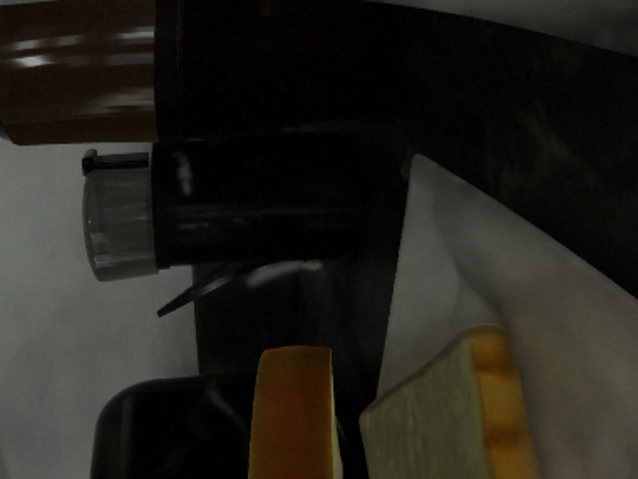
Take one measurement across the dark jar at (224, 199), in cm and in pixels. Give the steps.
Actual size ~ 12.6 cm
Edge pixels: (152, 204), (359, 192)
Apparent size = sqrt((359 - 152)**2 + (204 - 192)**2) = 207 px
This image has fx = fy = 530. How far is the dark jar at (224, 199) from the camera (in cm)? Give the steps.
Depth = focal length * actual size / apparent size = 530 * 12.6 / 207 = 32.3 cm
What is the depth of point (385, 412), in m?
0.229
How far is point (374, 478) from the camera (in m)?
0.239
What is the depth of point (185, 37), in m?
0.218
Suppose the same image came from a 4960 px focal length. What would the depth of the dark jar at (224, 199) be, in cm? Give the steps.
Depth = focal length * actual size / apparent size = 4960 * 12.6 / 207 = 301.9 cm
